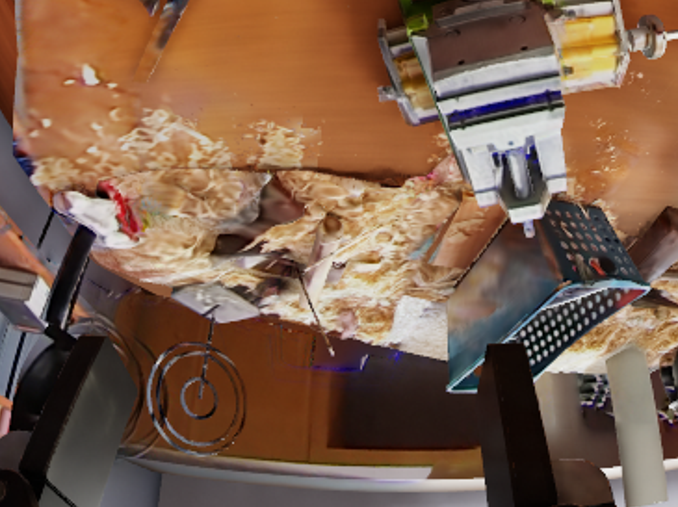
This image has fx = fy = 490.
How far is the surface at (x=582, y=47) from me, looking through this camera? Answer in a sentence. The depth of the surface at (x=582, y=47) is 30.9 cm.
Depth check: which is nearer the camera, the surface at (x=223, y=246) or the surface at (x=119, y=403)? Answer in a sentence. Comparing the surface at (x=223, y=246) and the surface at (x=119, y=403), the smaller distance from the camera belongs to the surface at (x=119, y=403).
Say the depth of the surface at (x=342, y=223). Answer in a sentence. From the lens, the surface at (x=342, y=223) is about 55.9 cm away.
What's the range from the camera to the surface at (x=552, y=255)? Answer in a sentence. The camera is separated from the surface at (x=552, y=255) by 45.7 cm.
Which one is more in the foreground, the surface at (x=626, y=379) or the surface at (x=420, y=177)? Answer in a sentence. Looking at the surface at (x=626, y=379) and the surface at (x=420, y=177), the camera sits closer to the surface at (x=420, y=177).
